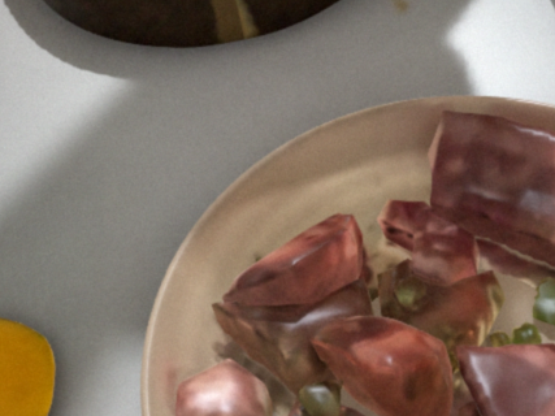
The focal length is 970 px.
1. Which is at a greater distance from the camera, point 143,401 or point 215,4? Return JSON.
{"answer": "point 215,4"}
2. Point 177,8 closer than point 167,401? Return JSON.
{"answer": false}
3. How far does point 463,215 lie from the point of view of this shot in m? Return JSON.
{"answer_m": 0.425}
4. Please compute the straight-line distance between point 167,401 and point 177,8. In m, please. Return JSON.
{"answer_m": 0.229}
